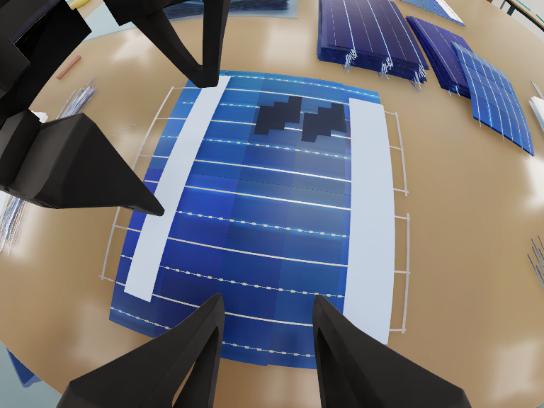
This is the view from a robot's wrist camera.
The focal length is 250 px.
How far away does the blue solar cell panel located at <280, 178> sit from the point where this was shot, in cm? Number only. 15.8
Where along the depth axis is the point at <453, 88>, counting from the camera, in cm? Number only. 19.6
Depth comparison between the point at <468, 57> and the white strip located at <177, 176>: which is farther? point at <468, 57>
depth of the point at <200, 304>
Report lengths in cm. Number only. 12.9
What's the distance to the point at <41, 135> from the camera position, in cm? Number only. 4.0
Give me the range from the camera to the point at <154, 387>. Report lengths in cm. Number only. 3.8
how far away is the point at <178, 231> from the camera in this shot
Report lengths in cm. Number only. 14.5
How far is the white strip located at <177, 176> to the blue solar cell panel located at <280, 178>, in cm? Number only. 6.9
